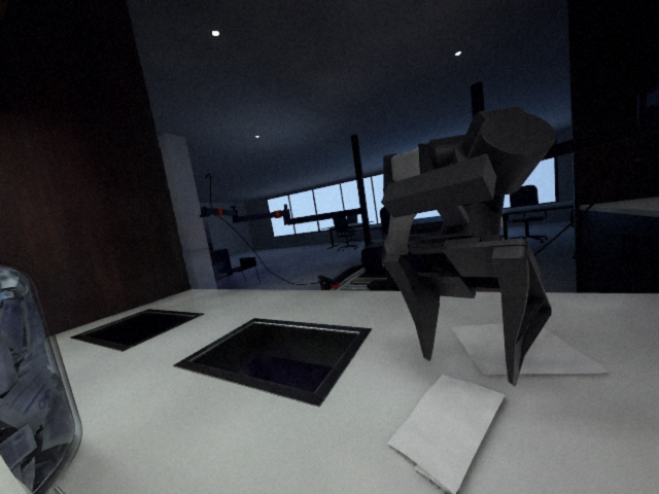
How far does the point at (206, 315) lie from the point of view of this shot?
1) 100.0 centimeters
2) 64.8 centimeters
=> 2
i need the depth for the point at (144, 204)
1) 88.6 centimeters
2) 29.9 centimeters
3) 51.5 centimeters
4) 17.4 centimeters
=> 1
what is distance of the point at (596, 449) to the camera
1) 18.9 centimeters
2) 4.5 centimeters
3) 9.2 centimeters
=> 1
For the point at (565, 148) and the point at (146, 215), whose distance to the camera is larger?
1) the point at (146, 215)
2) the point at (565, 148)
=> 1
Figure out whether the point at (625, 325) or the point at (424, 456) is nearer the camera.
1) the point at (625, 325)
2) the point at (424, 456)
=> 2
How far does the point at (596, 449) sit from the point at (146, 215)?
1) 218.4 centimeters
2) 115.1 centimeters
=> 2
